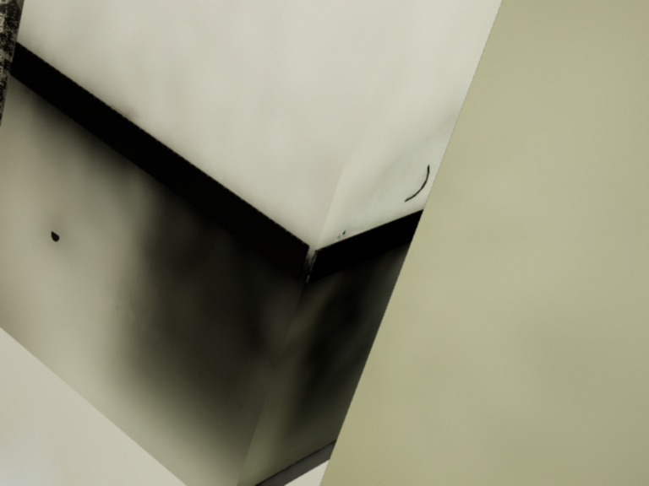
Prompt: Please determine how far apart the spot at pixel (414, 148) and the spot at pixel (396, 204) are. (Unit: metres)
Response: approximately 0.19 m

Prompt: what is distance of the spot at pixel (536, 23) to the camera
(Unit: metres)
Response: approximately 3.44 m

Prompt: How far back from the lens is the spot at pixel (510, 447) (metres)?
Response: approximately 3.81 m

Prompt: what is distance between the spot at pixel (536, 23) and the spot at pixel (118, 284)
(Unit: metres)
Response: approximately 1.61 m

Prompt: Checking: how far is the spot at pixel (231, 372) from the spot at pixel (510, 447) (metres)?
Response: approximately 0.86 m

